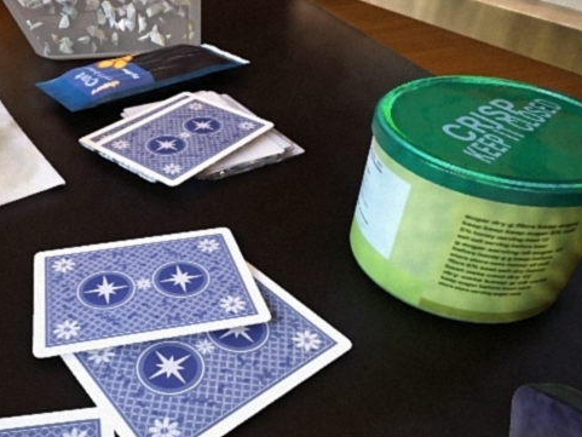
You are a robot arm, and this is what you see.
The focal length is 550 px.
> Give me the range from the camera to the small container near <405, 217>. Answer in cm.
21.4 cm
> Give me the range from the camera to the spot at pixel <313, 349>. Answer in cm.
20.4 cm
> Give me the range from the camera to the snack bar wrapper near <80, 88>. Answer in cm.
33.7 cm
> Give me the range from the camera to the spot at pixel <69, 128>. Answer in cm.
32.1 cm
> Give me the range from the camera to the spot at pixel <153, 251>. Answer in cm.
23.6 cm
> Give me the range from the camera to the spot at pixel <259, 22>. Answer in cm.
50.6 cm
